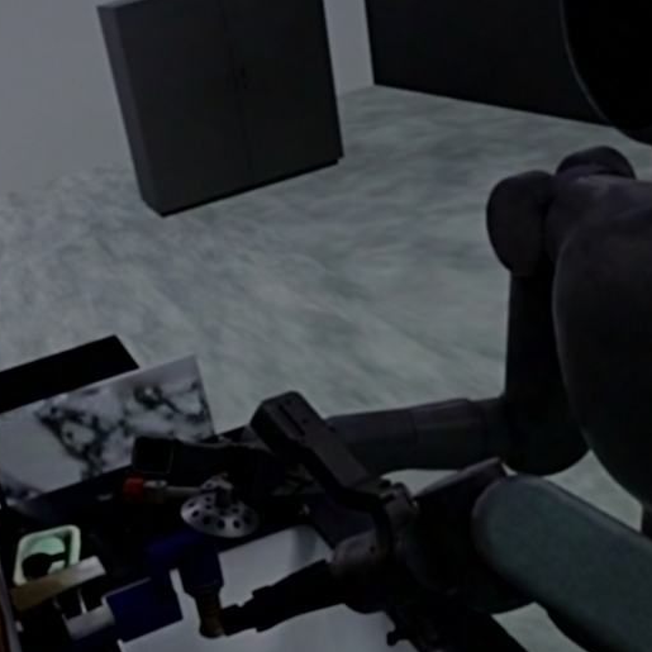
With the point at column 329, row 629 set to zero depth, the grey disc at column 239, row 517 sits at -37.5 centimeters.
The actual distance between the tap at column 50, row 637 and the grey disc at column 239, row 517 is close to 24.6 centimeters.
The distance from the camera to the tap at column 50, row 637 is 92.4 centimeters.
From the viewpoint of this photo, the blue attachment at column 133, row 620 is 97.2 centimeters away.
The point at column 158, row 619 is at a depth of 98.7 centimeters.
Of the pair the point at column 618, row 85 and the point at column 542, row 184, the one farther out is the point at column 542, row 184.
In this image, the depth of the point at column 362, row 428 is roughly 118.5 centimeters.
